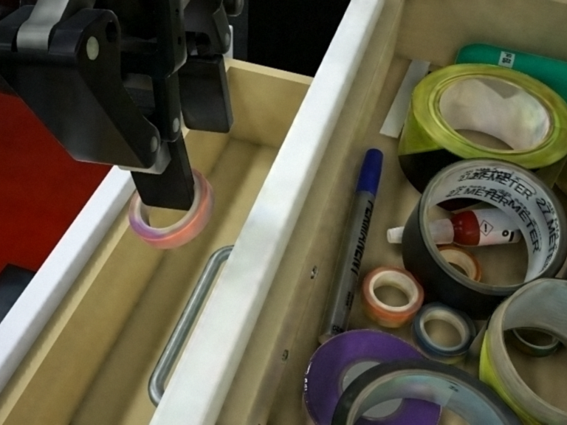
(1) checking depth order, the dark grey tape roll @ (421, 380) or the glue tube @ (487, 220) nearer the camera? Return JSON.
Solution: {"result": "dark grey tape roll"}
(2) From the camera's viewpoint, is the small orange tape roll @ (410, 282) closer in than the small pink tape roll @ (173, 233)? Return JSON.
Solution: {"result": false}
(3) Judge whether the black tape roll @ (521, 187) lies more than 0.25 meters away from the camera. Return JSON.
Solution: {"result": true}
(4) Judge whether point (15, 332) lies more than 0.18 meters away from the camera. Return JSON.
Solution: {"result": true}
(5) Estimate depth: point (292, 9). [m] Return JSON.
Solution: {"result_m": 1.546}
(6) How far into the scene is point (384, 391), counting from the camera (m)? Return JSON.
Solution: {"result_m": 0.320}
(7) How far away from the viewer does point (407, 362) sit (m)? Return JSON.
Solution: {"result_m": 0.321}
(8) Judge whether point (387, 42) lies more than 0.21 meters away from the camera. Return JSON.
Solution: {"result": true}
